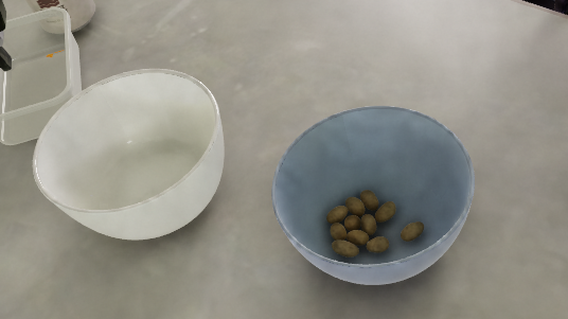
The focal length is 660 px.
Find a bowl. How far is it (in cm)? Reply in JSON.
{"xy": [116, 155], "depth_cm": 61.6}
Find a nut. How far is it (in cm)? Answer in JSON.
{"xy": [342, 246], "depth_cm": 52.2}
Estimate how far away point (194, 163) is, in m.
0.611
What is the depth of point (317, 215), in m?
0.545
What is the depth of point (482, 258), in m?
0.520
